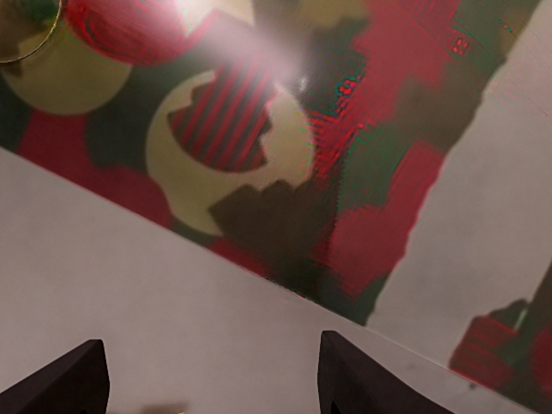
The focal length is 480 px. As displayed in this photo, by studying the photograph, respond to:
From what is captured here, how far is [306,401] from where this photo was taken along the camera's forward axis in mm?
165

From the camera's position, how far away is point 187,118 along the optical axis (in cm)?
16.6

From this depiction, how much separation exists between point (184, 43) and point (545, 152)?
0.427 feet

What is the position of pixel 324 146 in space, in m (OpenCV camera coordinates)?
(0.016, -0.020, 0.169)

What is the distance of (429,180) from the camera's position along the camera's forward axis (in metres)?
0.171

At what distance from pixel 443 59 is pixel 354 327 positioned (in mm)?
97

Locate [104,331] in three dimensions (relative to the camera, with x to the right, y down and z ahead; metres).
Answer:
(-0.060, 0.044, 0.160)

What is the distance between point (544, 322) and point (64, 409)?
162 millimetres

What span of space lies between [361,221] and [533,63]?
80mm

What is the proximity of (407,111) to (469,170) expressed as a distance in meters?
0.030

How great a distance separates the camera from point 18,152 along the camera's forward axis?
0.161 m

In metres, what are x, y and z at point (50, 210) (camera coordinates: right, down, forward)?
(-0.079, 0.001, 0.161)

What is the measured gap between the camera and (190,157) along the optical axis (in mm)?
165

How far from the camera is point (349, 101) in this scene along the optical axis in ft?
0.559

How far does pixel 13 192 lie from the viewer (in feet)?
0.525

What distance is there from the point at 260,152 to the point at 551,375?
0.129 metres

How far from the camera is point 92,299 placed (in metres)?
0.161

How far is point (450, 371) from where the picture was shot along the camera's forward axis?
0.554ft
